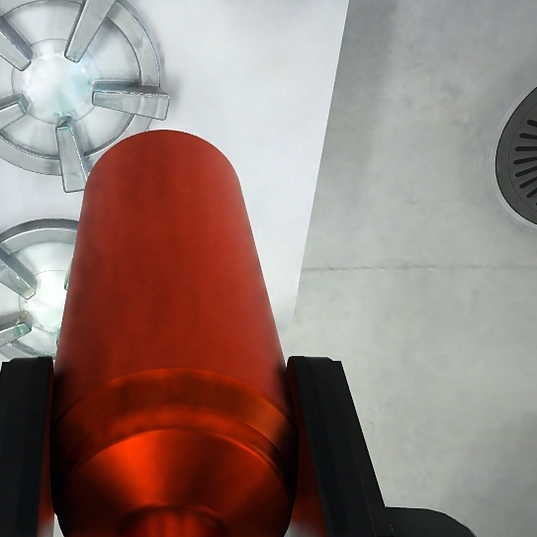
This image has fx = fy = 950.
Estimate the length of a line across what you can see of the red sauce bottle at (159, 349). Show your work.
Actual size ≈ 3.2 cm
Endpoints: (57, 349), (281, 349)
Size in pixels = 281 - 57 = 224 px
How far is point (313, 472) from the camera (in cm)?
11.3
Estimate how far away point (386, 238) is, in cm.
119.3
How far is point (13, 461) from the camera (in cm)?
11.4
